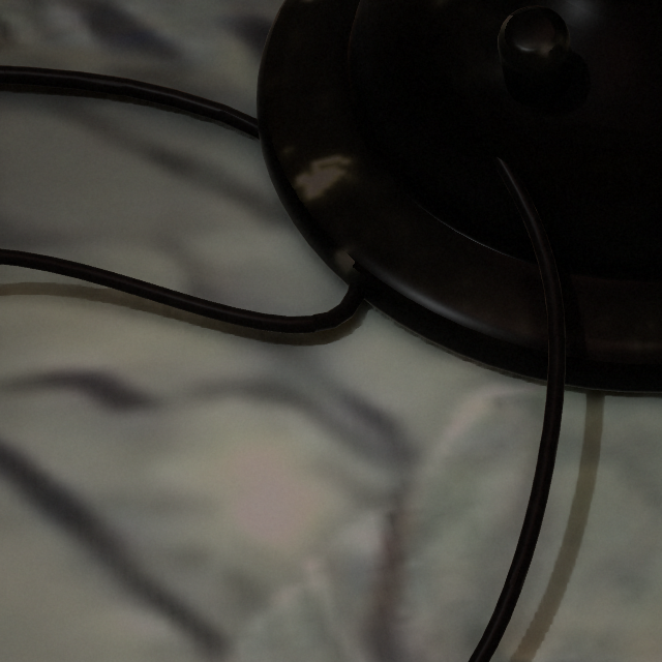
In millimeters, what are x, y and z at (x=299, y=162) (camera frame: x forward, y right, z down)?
(530, -10, -53)

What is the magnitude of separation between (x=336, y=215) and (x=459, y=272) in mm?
43

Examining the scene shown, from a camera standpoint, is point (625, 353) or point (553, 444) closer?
point (553, 444)

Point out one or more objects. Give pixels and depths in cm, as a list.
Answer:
- black power cord (553, 372): 46.0 cm

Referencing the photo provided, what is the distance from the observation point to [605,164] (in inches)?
18.96

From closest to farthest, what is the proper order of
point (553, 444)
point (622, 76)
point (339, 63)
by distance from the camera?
point (553, 444)
point (622, 76)
point (339, 63)

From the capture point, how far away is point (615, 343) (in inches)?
19.26

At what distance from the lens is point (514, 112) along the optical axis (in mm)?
487

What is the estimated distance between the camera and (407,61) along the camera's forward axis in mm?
509

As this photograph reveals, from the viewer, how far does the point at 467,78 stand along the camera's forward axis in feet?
1.62

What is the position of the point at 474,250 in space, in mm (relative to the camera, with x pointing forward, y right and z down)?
(505, 43, -24)

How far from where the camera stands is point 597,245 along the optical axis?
1.615 feet

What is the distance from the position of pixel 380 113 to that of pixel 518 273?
0.219 feet

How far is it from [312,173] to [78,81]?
9.3 centimetres

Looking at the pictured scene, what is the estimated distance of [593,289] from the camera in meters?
0.50

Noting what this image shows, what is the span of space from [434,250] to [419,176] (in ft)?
0.08

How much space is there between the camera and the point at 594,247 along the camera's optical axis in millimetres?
493
